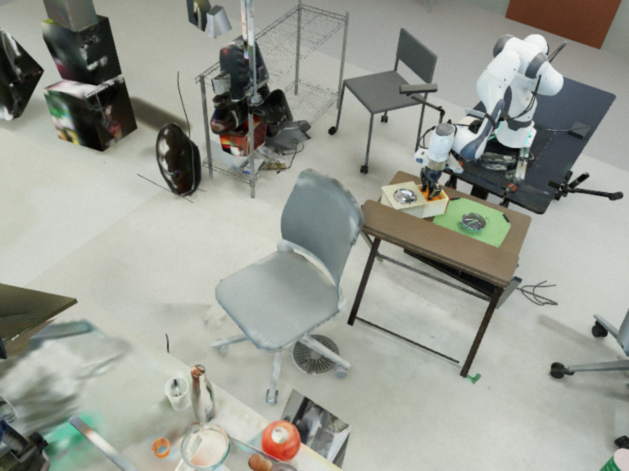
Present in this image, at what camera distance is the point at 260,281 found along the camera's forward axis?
8.075ft

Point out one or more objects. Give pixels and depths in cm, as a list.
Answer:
- black handheld controller [510, 160]: 266.6 cm
- cream box [436, 207]: 242.0 cm
- wheeled chair [559, 369]: 272.0 cm
- side chair [382, 87]: 370.1 cm
- silver pot [475, 227]: 242.5 cm
- light grey chair [278, 287]: 244.3 cm

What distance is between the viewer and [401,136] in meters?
4.116

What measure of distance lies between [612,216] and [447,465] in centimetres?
210.3

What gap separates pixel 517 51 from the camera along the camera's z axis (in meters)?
2.193

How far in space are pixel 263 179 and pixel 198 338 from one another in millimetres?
1257

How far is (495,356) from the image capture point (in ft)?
9.257

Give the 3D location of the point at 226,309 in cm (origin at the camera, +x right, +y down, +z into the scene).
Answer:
(-36.4, 30.6, 236.8)

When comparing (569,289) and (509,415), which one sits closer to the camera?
(509,415)

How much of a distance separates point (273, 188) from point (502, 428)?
1.920 m

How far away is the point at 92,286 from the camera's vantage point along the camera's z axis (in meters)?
2.979

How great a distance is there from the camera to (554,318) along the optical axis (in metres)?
3.015

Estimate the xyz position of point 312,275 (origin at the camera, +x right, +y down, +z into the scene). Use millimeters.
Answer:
(-9, 174, 2510)

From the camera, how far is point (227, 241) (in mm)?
3267

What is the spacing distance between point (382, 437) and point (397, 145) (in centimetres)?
217.3

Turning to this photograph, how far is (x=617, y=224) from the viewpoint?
357.7cm

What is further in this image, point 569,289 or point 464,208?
point 569,289

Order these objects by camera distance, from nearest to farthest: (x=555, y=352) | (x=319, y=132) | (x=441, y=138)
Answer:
(x=441, y=138), (x=555, y=352), (x=319, y=132)
